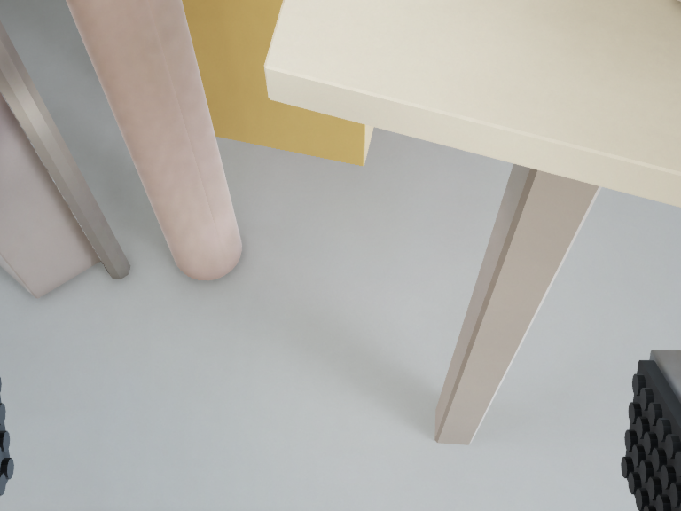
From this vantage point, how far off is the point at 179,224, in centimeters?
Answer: 101.1
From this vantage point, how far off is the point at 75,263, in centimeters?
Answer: 113.3
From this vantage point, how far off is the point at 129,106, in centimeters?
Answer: 80.6
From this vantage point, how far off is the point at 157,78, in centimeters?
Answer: 77.3
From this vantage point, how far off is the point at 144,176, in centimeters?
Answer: 93.4
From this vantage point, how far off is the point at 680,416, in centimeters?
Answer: 13.0
